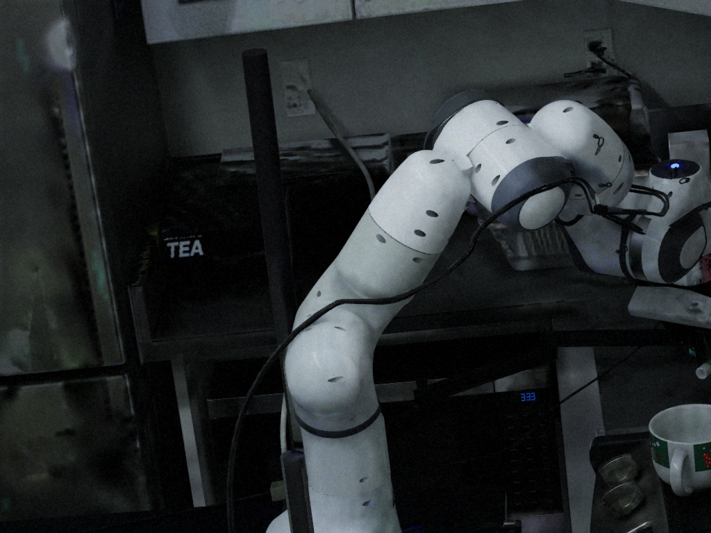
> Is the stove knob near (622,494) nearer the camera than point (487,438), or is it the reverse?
the stove knob near (622,494)
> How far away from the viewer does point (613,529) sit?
3.46 metres
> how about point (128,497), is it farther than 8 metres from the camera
no
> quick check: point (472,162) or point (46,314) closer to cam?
point (472,162)
